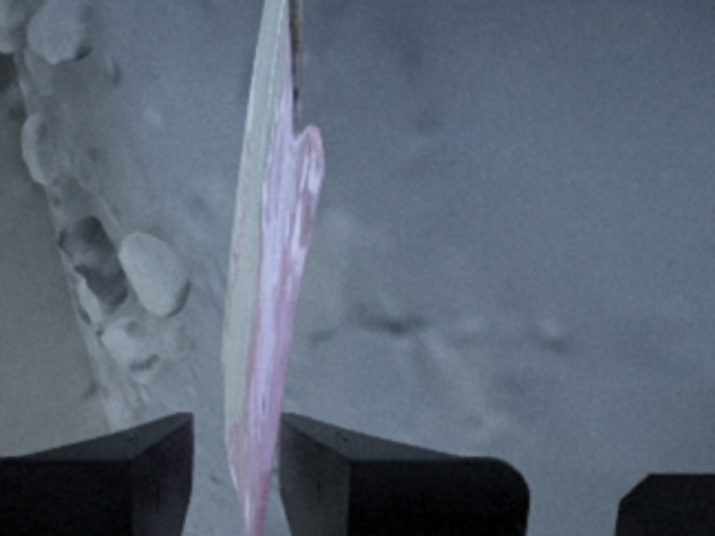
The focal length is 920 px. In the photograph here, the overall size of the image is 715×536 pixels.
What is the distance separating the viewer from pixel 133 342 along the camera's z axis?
382mm

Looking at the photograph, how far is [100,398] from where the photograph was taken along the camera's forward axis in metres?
0.453

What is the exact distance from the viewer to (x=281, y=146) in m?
0.201

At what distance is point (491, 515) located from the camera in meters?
0.151

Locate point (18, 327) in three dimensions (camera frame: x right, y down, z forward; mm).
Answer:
(-158, 28, 415)

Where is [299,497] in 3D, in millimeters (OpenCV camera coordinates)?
(-12, 46, 185)

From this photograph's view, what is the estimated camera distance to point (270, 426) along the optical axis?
7.60 inches

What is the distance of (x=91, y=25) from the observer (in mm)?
339

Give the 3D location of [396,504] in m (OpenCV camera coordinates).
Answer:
(0.006, 0.038, 0.148)

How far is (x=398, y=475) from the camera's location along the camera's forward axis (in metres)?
0.147

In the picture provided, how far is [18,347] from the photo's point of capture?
416mm

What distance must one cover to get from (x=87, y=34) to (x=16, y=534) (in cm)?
24.2

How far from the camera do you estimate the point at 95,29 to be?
1.124 ft
